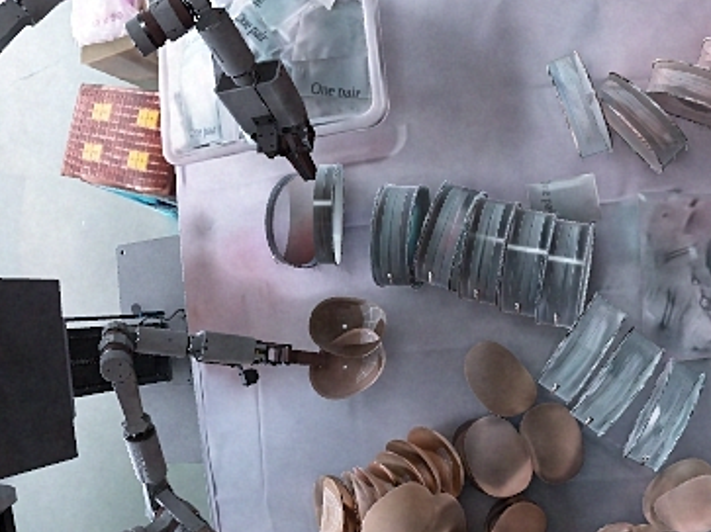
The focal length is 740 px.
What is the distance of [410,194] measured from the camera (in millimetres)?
1105

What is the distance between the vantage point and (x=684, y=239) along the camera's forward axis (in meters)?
1.022

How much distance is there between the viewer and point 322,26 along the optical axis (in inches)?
44.67

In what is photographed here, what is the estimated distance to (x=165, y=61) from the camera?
1246mm

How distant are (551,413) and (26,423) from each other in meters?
0.776

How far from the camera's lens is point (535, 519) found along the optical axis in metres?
1.071

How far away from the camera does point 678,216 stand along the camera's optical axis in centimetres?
103.6

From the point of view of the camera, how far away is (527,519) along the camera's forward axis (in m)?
1.066

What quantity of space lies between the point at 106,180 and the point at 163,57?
570 mm

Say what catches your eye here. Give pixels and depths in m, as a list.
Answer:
- clear short cylinder (568, 284): 1.001 m

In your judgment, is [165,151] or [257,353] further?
[165,151]

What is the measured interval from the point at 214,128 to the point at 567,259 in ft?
2.025

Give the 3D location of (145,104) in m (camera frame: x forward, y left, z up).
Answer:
(1.696, 0.505, 0.389)

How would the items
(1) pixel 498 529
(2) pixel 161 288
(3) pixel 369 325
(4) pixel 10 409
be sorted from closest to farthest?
(4) pixel 10 409
(1) pixel 498 529
(3) pixel 369 325
(2) pixel 161 288

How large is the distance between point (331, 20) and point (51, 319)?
630 millimetres

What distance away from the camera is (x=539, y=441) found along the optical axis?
107.1 cm

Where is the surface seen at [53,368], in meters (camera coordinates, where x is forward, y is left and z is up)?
(1.011, 0.444, -0.144)

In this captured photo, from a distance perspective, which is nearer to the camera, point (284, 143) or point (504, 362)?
point (284, 143)
